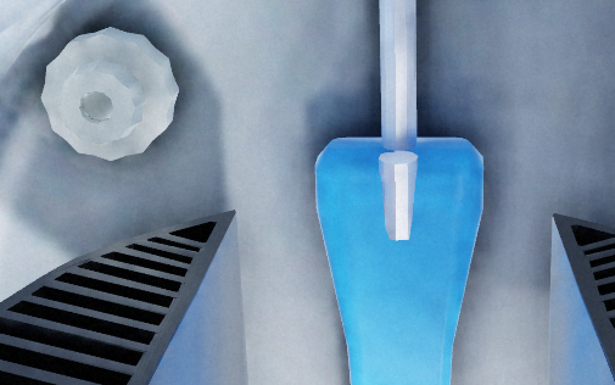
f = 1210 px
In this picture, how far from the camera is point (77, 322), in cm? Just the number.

11.2

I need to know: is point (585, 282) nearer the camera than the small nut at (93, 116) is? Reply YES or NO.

YES

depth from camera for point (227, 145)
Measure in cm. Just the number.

14.5

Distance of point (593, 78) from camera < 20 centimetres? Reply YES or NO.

YES

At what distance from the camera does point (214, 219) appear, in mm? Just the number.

130

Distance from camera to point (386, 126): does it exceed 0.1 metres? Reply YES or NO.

YES

